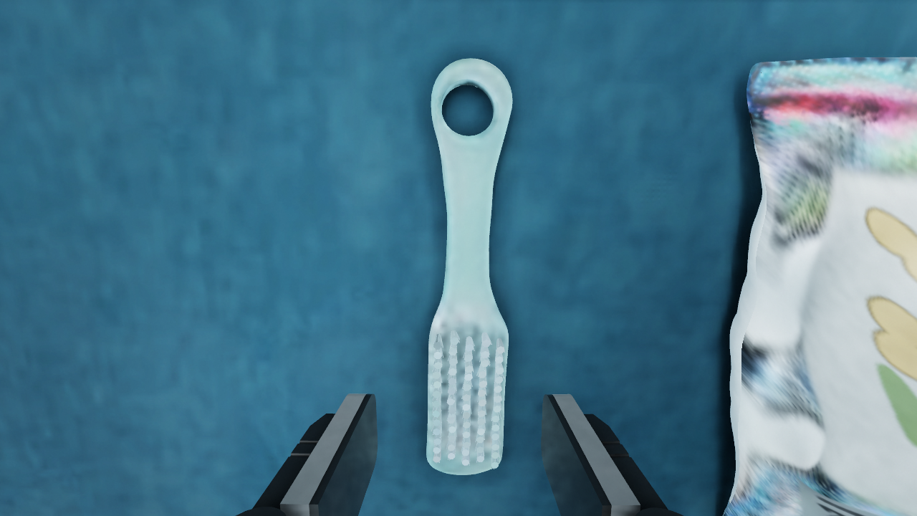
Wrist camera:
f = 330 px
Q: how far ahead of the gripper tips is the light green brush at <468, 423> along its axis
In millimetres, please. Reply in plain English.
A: About 33 millimetres.
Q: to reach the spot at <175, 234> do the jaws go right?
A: no
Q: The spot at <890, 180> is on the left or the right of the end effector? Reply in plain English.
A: right
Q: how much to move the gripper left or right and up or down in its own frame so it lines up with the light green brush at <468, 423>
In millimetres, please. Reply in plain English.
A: Move the gripper 3 millimetres to the right and 20 millimetres down.
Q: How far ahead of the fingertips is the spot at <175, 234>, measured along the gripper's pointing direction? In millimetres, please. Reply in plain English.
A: It's 47 millimetres.
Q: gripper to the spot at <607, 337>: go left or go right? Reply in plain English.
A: Right!
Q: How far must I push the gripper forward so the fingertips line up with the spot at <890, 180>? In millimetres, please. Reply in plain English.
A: It's 12 millimetres.
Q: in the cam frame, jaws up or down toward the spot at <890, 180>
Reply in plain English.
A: Nudge it up.
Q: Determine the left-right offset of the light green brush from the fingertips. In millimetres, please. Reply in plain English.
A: About 3 millimetres to the right.
